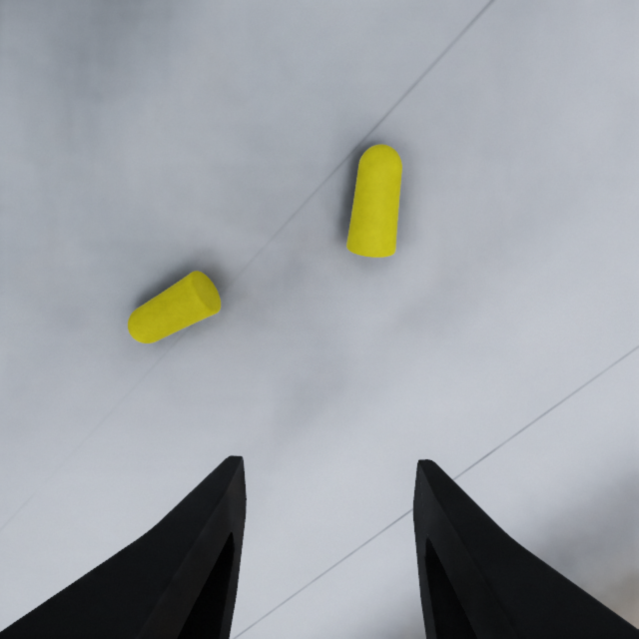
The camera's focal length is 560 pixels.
Q: how far ahead of the gripper tips is point column 292, row 461 along its axis
Give it in cm. Use a full sentence.
A: Ignoring sideways offset, point column 292, row 461 is ahead of the fingertips along the gripper's pointing direction by 4.4 cm.
Q: how far ahead of the gripper tips is point column 475, row 402 along its axis
Give it in cm. Use a full sentence.
A: Ignoring sideways offset, point column 475, row 402 is ahead of the fingertips along the gripper's pointing direction by 4.4 cm.
Q: how far ahead of the gripper tips is point column 560, row 477 along its axis
Give it in cm. Use a full sentence.
A: Ignoring sideways offset, point column 560, row 477 is ahead of the fingertips along the gripper's pointing direction by 4.5 cm.
Q: Is the gripper to the left of point column 560, row 477 in the image? True or false?
A: True.
Q: Point column 475, row 402 sideways from the fingers: how far (cm)? Use a full sentence.
A: Measured sideways from the fingers, the position of point column 475, row 402 is 4.1 cm to the right.
Q: Point column 292, row 461 right of the gripper? True or false?
A: False.
